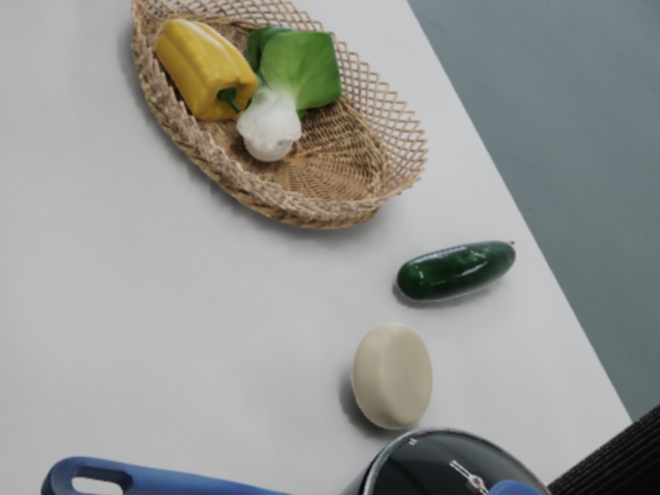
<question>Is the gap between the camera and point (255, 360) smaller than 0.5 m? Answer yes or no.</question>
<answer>no</answer>
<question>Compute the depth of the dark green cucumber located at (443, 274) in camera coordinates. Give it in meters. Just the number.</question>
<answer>0.778</answer>
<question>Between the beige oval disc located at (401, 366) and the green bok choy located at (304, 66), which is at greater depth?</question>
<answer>green bok choy</answer>
